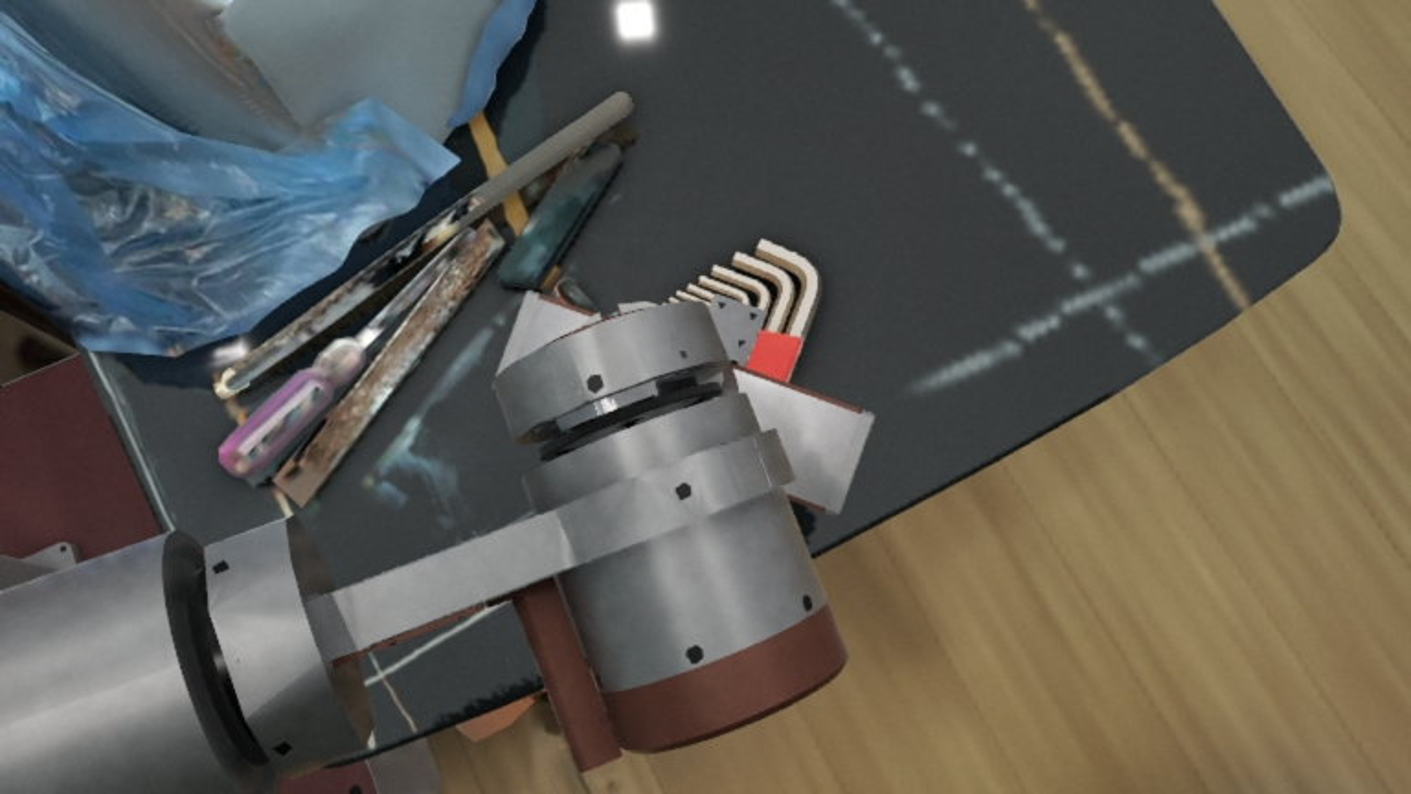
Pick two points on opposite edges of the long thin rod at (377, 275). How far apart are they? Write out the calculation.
Real size ≈ 30.2 cm
Opposite edges: (216, 391), (628, 97)
Size in the image = sqrt((628 - 216)^2 + (391 - 97)^2) = 506 px
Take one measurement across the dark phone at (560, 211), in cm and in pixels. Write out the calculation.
Real size ≈ 11.1 cm
Opposite edges: (513, 286), (605, 141)
Size in the image = sqrt((605 - 513)^2 + (286 - 141)^2) = 172 px
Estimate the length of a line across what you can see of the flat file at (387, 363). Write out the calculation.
Real size ≈ 20.0 cm
Opposite edges: (288, 494), (493, 226)
Size in the image = sqrt((493 - 288)^2 + (494 - 226)^2) = 337 px
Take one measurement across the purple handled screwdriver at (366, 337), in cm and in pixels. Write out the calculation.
Real size ≈ 19.5 cm
Opposite edges: (226, 470), (475, 236)
Size in the image = sqrt((475 - 226)^2 + (470 - 236)^2) = 342 px
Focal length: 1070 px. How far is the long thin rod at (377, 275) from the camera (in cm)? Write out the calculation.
Distance = focal length * real size / size in the image = 1070 * 30.2 / 506 = 63.9 cm
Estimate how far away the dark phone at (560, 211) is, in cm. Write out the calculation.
Distance = focal length * real size / size in the image = 1070 * 11.1 / 172 = 69.1 cm
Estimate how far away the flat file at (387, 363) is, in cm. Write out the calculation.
Distance = focal length * real size / size in the image = 1070 * 20.0 / 337 = 63.5 cm
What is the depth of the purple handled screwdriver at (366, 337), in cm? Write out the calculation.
Distance = focal length * real size / size in the image = 1070 * 19.5 / 342 = 61.0 cm
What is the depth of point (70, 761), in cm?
22.1
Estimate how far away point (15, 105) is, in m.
0.539
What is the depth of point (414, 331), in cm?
63.9
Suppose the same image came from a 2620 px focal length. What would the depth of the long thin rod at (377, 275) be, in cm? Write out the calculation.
Distance = focal length * real size / size in the image = 2620 * 30.2 / 506 = 156.4 cm
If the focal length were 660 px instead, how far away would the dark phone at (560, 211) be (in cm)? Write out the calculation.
Distance = focal length * real size / size in the image = 660 * 11.1 / 172 = 42.6 cm
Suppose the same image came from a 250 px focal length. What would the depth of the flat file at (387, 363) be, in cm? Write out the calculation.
Distance = focal length * real size / size in the image = 250 * 20.0 / 337 = 14.8 cm
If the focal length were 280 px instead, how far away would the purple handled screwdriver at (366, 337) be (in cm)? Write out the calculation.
Distance = focal length * real size / size in the image = 280 * 19.5 / 342 = 16.0 cm
